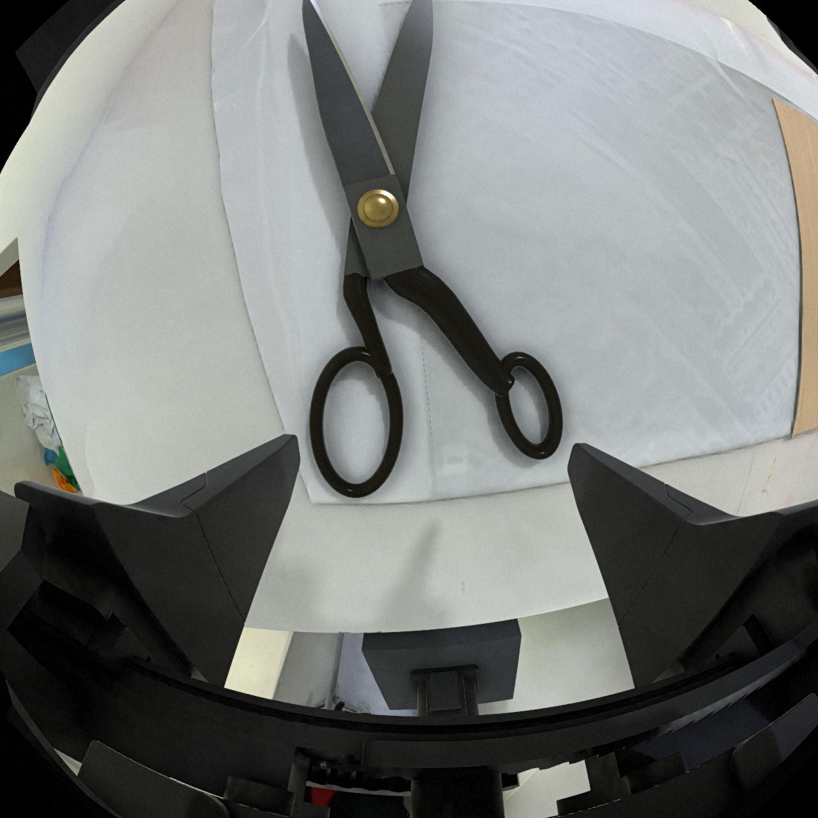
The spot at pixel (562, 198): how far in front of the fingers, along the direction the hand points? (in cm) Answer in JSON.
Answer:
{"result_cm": 8.6}
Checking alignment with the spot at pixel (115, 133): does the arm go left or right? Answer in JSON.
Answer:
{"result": "left"}
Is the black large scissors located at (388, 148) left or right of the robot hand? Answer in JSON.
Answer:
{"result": "left"}
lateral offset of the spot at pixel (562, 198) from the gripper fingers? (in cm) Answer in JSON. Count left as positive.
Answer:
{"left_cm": -6.5}
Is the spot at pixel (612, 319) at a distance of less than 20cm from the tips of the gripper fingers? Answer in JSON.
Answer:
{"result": true}
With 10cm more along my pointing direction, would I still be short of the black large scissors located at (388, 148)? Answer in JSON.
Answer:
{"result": false}
